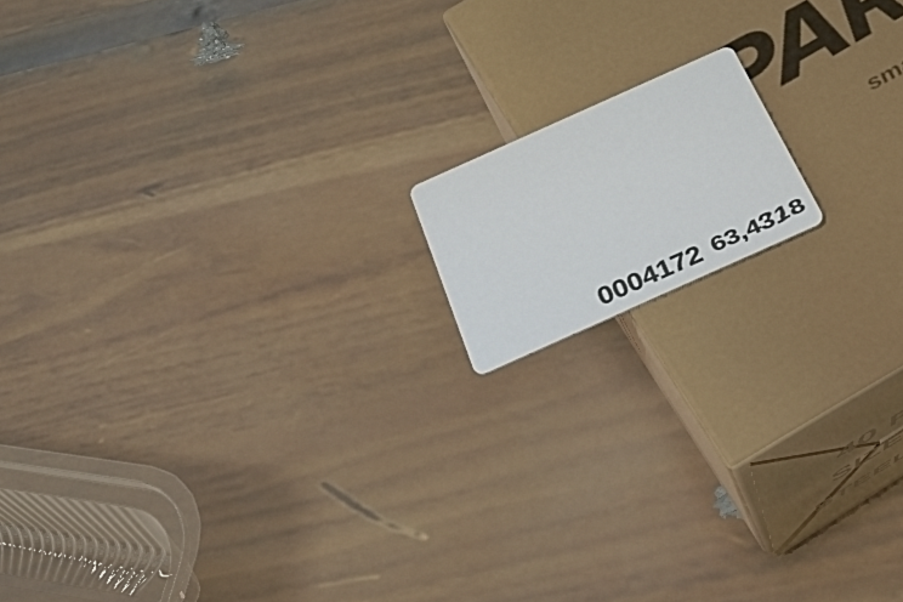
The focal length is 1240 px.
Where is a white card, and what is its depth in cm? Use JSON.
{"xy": [561, 202], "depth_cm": 29.6}
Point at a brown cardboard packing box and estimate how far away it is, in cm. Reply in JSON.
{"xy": [853, 345], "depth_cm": 27.2}
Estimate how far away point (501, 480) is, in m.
0.361
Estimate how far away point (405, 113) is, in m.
0.419
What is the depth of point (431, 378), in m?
0.378
